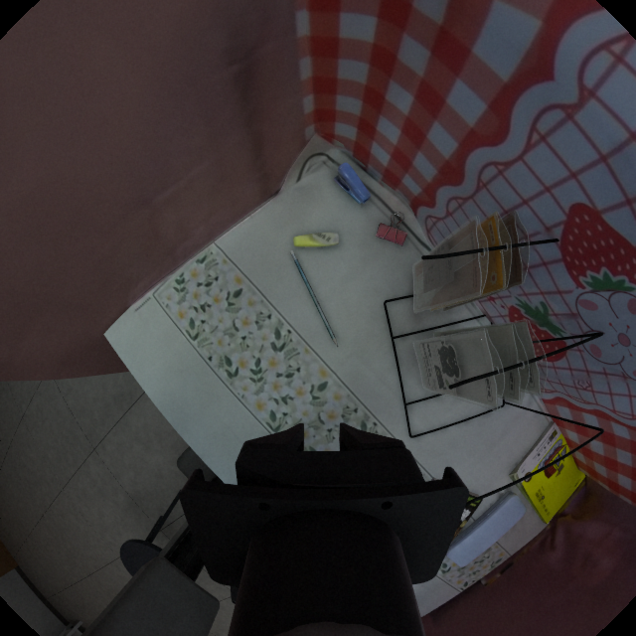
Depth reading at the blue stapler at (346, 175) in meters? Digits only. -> 0.476
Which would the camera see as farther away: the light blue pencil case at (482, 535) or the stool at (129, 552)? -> stool
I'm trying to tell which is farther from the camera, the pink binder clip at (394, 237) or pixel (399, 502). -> pink binder clip at (394, 237)
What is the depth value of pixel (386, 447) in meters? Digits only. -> 0.108
